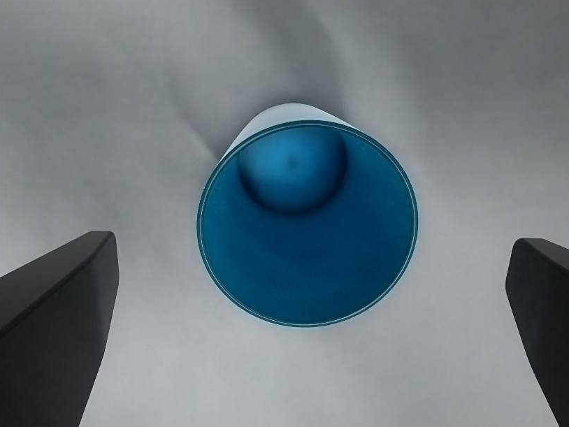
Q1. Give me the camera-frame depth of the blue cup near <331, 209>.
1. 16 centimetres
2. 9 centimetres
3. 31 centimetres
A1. 1.

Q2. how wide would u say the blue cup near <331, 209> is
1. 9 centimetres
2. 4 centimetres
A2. 2.

